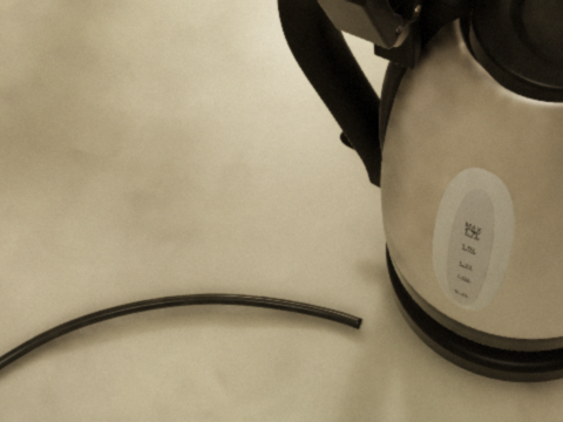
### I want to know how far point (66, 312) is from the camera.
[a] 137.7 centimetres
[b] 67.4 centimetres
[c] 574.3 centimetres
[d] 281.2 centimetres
b

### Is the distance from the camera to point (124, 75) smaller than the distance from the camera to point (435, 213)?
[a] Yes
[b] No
b

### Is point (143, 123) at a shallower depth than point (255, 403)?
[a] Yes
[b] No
b

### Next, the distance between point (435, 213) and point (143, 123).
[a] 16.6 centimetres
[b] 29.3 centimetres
b

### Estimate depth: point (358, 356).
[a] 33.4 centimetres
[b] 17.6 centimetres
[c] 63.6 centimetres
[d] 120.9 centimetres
c

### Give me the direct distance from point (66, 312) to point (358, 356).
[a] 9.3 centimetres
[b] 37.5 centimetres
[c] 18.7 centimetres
c

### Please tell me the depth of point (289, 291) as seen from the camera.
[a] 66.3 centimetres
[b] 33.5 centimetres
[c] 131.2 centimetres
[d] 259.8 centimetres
a

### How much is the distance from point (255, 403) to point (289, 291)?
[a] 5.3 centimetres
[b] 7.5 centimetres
b

